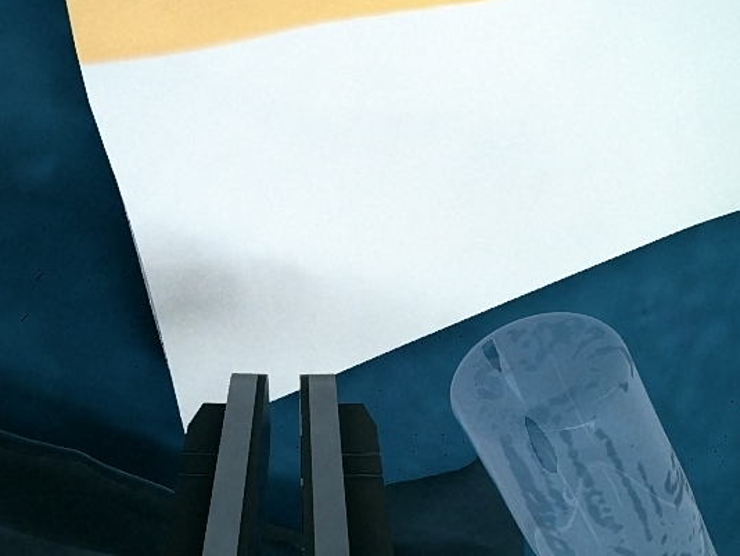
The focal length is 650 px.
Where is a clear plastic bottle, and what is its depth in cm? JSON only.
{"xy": [586, 438], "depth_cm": 17.7}
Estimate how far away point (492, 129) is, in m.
0.170
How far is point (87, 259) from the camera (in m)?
0.185
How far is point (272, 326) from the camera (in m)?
0.171
